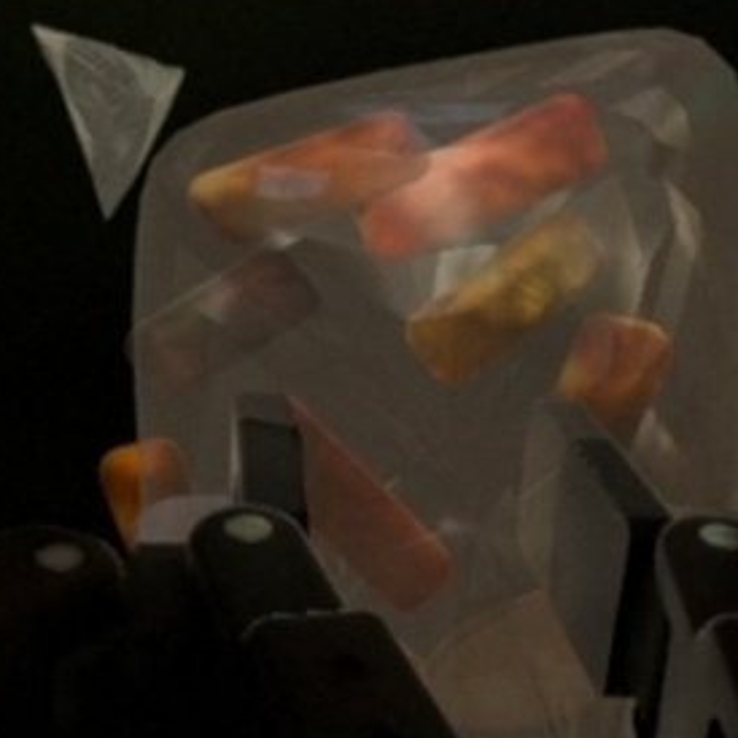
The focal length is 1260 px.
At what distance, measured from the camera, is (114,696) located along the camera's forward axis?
4.65 inches

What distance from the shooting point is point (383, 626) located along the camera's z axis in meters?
0.104

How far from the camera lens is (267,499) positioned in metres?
0.138

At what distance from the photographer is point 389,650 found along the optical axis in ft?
0.329

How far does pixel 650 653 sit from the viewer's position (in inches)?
5.45

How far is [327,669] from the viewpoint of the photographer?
0.317 ft

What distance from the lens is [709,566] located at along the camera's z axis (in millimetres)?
127

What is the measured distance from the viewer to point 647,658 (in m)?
0.139
